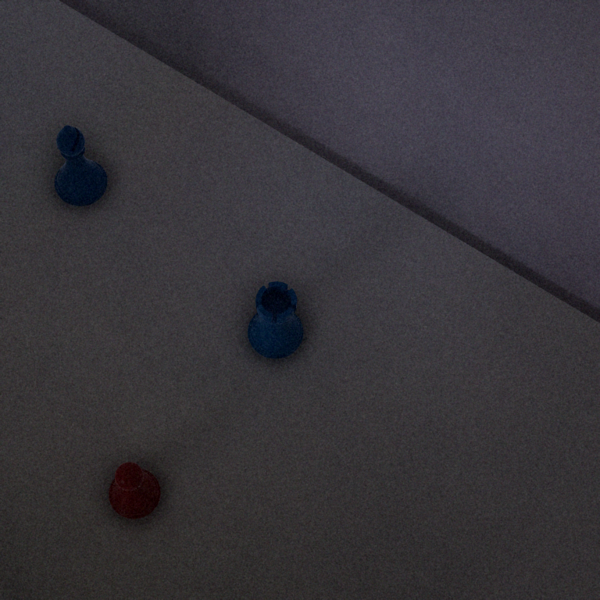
Work out how far the surface at (548, 404) is from the camera's viewpoint. Give it in inches. Leave out the unit. 15.0
does the camera sit more than 6 inches from the surface at (458, 56)
Answer yes or no. yes
i need the depth for the blue bishop at (77, 188)
Give it in inches. Leave out the unit. 15.7
